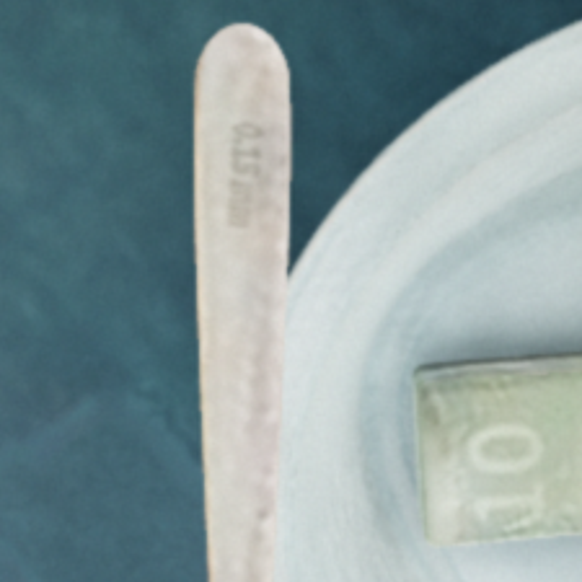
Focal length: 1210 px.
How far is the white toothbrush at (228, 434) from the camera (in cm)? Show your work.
True size ≈ 1.3 cm
Endpoints: (201, 434), (278, 434)
Size in pixels = 278 - 201 = 77 px
Depth = focal length × true size / size in pixels = 1210 × 1.3 / 77 = 20.4 cm
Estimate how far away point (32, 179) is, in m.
0.38
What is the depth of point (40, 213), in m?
0.38
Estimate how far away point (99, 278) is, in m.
0.39
